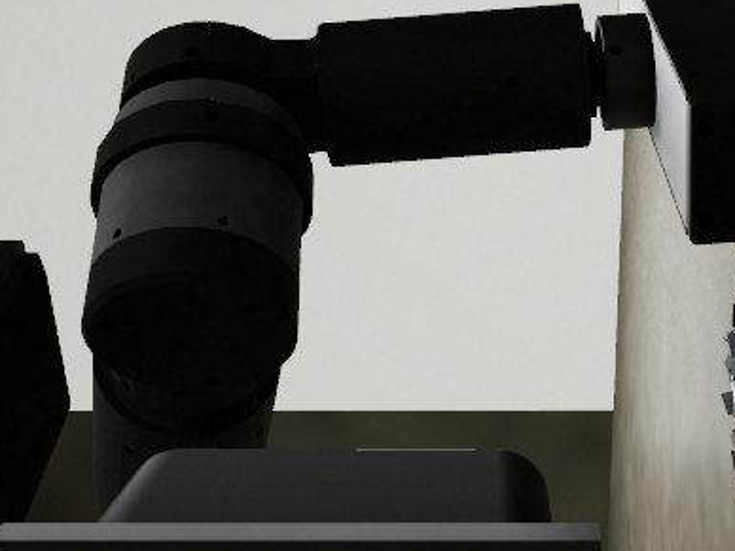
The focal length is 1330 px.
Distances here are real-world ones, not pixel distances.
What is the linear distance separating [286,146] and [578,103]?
0.09m

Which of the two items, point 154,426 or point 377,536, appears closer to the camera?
point 377,536

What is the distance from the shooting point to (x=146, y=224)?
36.8 cm

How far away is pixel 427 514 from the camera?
0.217 ft

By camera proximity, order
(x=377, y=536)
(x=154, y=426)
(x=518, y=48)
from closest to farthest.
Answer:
(x=377, y=536), (x=518, y=48), (x=154, y=426)

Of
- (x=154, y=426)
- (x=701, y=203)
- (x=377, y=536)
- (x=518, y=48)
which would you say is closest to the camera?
(x=377, y=536)

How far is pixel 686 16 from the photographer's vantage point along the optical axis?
1.303 feet

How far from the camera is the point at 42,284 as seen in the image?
0.525 ft

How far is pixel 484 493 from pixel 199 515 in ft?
0.05

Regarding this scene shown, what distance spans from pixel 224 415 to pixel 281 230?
116 millimetres

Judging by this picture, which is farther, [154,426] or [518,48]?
[154,426]

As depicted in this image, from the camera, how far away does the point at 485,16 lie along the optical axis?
1.349 feet

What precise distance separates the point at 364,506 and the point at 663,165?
349 mm

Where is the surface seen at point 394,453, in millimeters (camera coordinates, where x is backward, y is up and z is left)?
(-76, -10, -2)

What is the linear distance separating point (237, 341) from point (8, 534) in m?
0.32

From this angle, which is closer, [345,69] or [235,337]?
[235,337]

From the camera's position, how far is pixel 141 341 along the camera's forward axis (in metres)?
0.38

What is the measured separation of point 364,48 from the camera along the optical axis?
1.336 feet

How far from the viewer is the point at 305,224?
0.41 meters

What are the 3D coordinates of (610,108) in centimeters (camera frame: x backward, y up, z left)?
(-40.8, 5.2, -7.6)

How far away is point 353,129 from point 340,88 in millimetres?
14

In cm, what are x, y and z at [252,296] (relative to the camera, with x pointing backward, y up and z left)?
(-36.2, -0.5, 3.1)

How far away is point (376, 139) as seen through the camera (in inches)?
16.21
